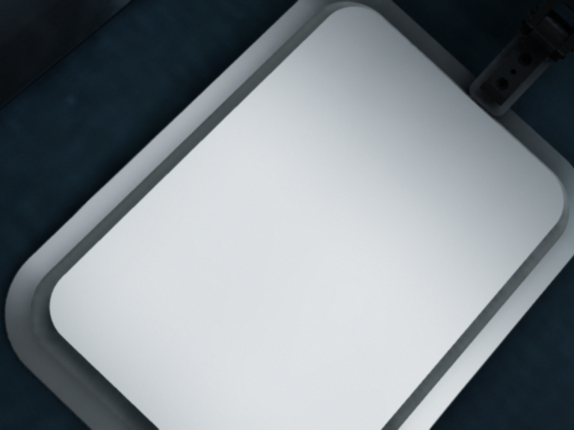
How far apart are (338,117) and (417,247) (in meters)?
0.073

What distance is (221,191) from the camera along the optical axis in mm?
507

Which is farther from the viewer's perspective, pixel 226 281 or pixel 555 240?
pixel 555 240

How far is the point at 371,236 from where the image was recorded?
51.5cm

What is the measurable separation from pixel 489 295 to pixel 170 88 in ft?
0.611

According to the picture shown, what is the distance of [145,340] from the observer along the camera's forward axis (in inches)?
19.00

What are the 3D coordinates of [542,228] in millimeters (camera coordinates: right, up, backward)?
(123, -7, -532)

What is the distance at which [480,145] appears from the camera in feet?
1.764

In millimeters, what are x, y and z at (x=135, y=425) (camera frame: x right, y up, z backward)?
(-67, -92, -480)

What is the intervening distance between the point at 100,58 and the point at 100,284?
4.85 inches

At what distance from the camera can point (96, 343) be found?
0.478m

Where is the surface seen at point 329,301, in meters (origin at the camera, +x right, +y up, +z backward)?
(0.020, -0.040, -0.503)

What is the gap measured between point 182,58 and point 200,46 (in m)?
0.012

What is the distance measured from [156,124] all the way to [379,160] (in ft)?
0.363

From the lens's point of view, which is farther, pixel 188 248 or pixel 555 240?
pixel 555 240

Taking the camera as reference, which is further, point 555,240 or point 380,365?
point 555,240

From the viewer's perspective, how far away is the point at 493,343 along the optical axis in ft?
1.730

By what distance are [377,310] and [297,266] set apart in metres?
0.042

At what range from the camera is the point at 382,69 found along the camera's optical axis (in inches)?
21.18

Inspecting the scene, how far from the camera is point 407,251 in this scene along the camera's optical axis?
516 millimetres

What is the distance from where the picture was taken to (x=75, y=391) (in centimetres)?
48.4
